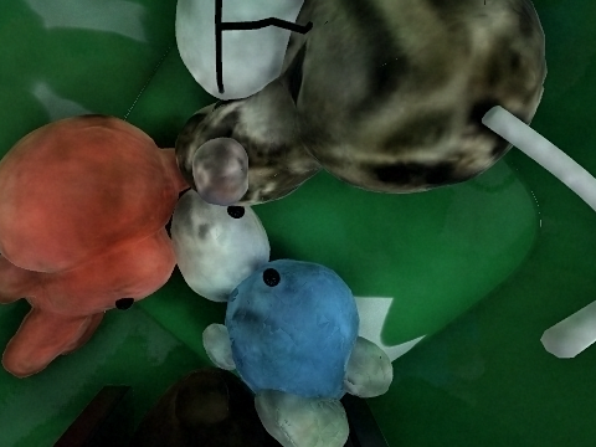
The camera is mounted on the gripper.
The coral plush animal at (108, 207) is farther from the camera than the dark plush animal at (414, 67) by 0.021 m.
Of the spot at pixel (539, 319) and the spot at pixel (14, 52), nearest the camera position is the spot at pixel (14, 52).
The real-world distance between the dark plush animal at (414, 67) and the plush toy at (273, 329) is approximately 0.046 m.
